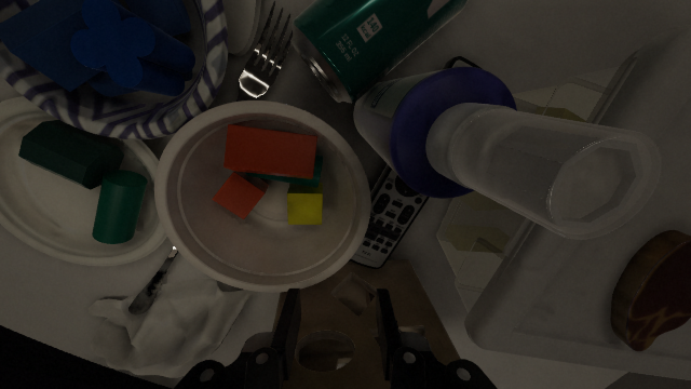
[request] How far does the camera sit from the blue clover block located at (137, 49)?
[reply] It's about 13.1 cm away.
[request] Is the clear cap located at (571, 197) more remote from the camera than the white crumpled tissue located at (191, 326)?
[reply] No
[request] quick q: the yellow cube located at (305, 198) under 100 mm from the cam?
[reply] No
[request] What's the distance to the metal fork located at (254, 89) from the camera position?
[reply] Around 20.2 cm.
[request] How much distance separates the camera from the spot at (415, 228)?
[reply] Somewhere near 27.3 cm.
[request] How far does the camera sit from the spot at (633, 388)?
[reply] 107.0 cm from the camera.
